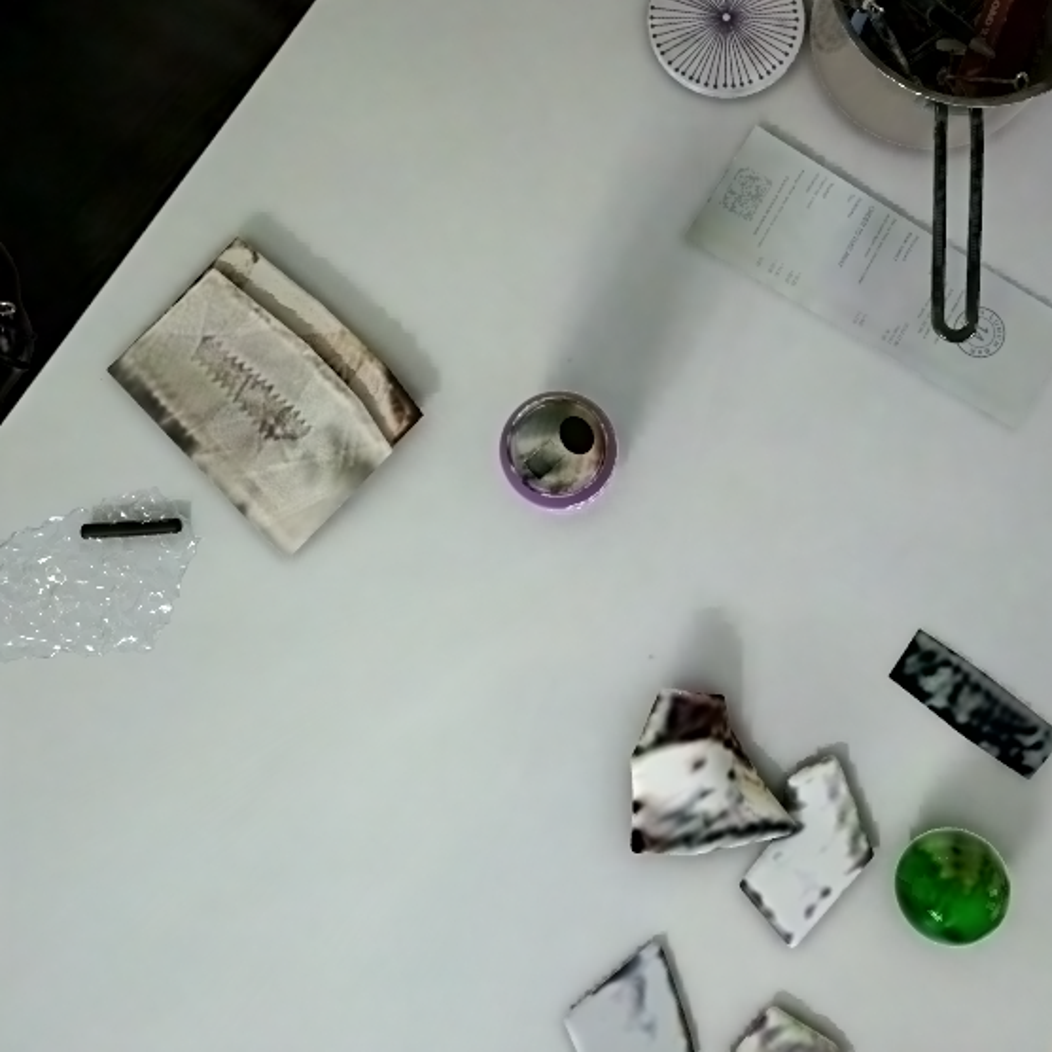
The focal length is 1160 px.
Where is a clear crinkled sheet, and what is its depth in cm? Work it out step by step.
Pixel: (70, 579)
Edges: (95, 507), (105, 652)
Size in pixels = √((105 - 95)² + (652 - 507)²) = 145 px
True size ≈ 9.1 cm
Depth = focal length · true size / size in pixels = 1160 · 9.1 / 145 = 72.8 cm
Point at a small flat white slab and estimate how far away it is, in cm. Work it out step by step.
Pixel: (837, 839)
Edges: (754, 904), (851, 793)
Size in pixels = √((851 - 754)² + (904 - 793)²) = 147 px
True size ≈ 9.0 cm
Depth = focal length · true size / size in pixels = 1160 · 9.0 / 147 = 71.0 cm
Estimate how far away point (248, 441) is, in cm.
72.9
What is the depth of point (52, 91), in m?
0.977
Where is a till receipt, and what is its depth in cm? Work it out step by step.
Pixel: (888, 262)
Edges: (721, 181), (1047, 371)
Size in pixels = √((1047 - 721)² + (371 - 181)²) = 377 px
True size ≈ 24.4 cm
Depth = focal length · true size / size in pixels = 1160 · 24.4 / 377 = 75.1 cm
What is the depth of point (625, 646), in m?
0.731
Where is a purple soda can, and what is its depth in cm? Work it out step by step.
Pixel: (568, 438)
Edges: (559, 389), (559, 514)
Size in pixels = 514 - 389 = 125 px
True size ≈ 6.9 cm
Depth = focal length · true size / size in pixels = 1160 · 6.9 / 125 = 64.0 cm
